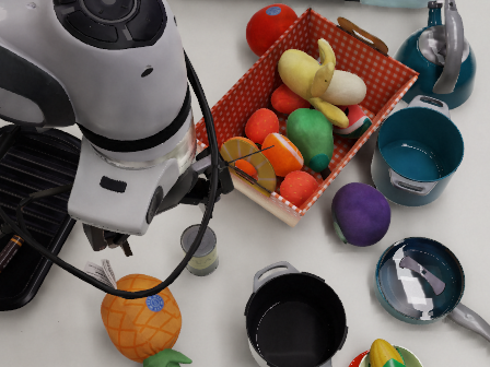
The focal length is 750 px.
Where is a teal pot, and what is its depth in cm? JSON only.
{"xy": [408, 174], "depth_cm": 103.2}
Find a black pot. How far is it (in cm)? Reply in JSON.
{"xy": [303, 310], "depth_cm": 92.5}
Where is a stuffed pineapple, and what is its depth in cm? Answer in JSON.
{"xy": [159, 327], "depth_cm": 84.0}
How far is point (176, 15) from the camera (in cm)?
110.4
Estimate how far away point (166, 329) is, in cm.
84.8
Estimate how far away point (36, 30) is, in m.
0.486
